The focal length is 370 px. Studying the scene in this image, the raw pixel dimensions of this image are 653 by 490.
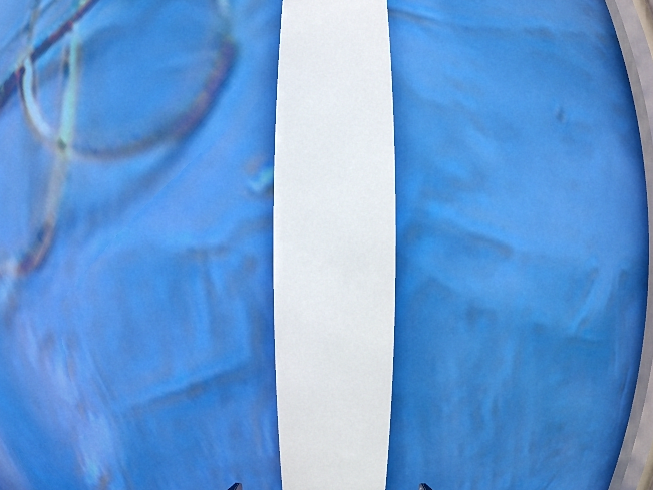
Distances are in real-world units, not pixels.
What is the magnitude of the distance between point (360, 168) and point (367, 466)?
123 mm

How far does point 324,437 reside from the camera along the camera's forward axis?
136mm

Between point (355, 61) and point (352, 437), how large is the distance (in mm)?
153

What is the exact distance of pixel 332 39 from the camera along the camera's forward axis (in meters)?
0.14

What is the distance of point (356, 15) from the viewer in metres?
0.14

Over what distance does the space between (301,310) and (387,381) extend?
1.74 inches

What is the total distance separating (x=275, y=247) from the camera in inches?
5.35

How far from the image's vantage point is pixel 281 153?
13.6 cm

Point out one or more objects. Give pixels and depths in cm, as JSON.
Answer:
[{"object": "white metal strip", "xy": [323, 223], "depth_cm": 13.5}]

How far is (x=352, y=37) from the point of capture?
135 millimetres

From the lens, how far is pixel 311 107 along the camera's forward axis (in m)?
0.14

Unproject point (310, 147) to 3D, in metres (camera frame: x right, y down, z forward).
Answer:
(-0.006, -0.037, 0.135)

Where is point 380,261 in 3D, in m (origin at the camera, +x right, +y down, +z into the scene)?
(0.020, 0.006, 0.135)

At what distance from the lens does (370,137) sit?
13.5 cm
